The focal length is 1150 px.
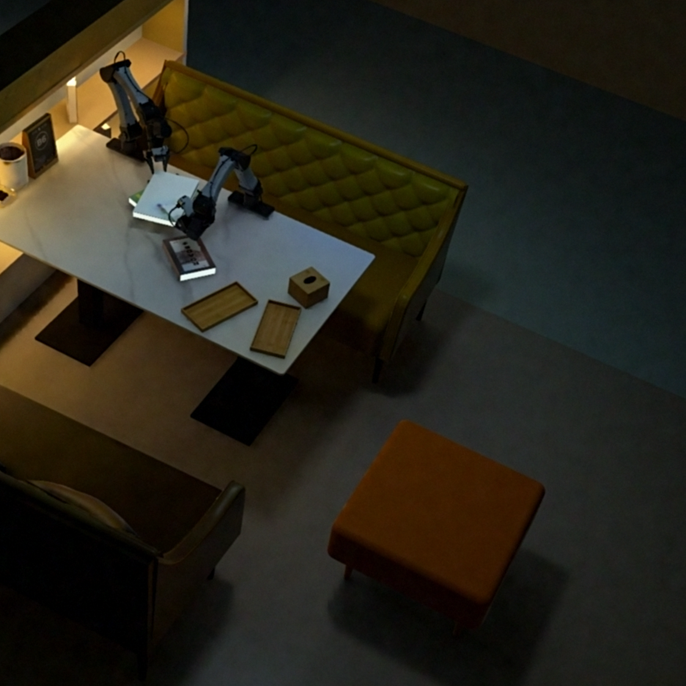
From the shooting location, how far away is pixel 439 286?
230.03 inches

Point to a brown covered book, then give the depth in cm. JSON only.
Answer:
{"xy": [188, 267], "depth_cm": 456.4}

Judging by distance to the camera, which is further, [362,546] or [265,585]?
[265,585]

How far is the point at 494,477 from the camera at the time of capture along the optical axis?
446.6 cm

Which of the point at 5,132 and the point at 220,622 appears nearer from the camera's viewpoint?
the point at 220,622

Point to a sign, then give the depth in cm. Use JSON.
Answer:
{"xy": [37, 163], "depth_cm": 484.1}

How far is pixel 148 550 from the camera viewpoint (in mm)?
3551

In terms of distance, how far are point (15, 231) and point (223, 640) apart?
1.817m

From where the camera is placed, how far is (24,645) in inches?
165.69

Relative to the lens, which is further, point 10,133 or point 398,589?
point 10,133

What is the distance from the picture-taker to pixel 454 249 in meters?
6.054

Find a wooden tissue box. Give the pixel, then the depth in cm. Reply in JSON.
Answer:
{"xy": [307, 295], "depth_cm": 448.6}

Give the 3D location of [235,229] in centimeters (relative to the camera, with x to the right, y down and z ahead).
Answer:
(-44.8, -47.5, 481.3)

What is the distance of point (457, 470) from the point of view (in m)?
4.468

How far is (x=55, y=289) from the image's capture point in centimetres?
547.2

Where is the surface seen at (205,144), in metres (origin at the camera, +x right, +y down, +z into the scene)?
(-0.652, -0.945, 5.482)

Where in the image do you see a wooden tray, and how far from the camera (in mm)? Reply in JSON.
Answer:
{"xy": [217, 313], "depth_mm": 4453}

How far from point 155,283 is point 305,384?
102.2 centimetres

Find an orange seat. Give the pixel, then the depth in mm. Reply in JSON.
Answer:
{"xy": [396, 531], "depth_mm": 4231}

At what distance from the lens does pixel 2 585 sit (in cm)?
436.5

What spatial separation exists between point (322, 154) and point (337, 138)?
3.82 inches

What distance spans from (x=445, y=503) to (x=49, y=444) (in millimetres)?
1499
